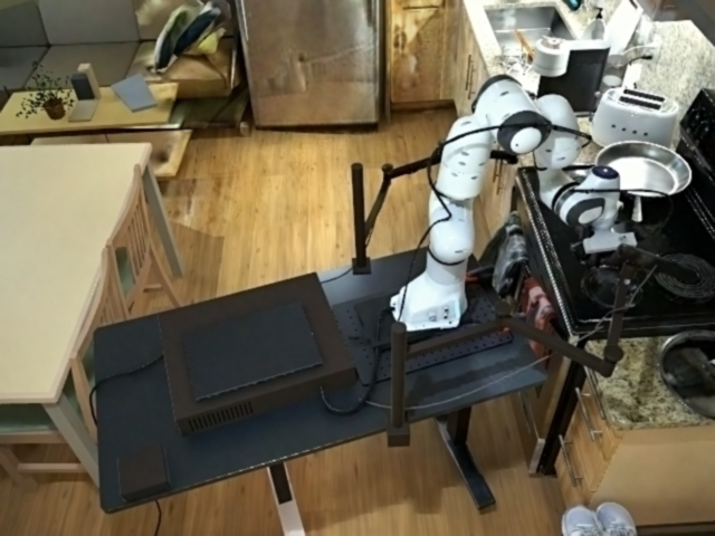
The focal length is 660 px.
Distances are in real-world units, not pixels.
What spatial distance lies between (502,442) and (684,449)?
0.857 metres

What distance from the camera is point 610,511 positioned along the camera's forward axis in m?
2.055

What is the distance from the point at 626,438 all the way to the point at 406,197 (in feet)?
7.111

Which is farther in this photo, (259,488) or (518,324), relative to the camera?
(259,488)

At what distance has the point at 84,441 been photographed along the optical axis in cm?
219.9

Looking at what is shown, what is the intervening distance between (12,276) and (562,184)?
186.5 cm

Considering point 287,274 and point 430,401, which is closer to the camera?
point 430,401

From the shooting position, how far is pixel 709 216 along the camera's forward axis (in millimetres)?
2161

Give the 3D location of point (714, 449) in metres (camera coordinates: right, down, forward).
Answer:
(1.033, 0.526, 1.901)

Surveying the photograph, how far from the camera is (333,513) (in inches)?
97.31

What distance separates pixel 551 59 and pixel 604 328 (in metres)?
1.159

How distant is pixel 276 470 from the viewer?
87.87 inches

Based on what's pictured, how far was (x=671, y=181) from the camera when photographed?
2.284 meters

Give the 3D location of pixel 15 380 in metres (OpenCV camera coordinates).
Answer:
(-1.043, 0.342, 2.000)

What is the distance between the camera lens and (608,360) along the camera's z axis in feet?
4.574

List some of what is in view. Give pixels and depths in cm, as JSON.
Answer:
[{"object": "drip pan", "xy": [590, 279], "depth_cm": 202.4}]

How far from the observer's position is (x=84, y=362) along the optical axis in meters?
2.445

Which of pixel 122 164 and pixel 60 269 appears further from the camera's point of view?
pixel 122 164
